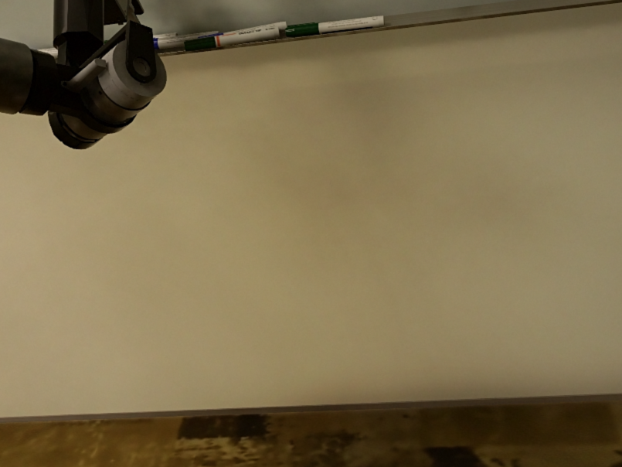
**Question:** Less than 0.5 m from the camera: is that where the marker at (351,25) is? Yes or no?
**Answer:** No

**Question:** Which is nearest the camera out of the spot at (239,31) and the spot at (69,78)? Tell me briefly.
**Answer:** The spot at (69,78) is closest.

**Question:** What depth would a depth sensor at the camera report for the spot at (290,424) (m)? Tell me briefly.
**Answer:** The depth is 1.78 m.

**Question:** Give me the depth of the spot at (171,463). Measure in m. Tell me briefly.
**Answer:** The camera is 1.74 m from the spot at (171,463).

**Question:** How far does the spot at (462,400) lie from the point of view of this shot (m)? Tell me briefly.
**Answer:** Around 1.74 m.

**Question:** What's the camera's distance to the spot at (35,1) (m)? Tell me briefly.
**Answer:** I'd say 1.36 m.

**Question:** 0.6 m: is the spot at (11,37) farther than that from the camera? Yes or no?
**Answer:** Yes

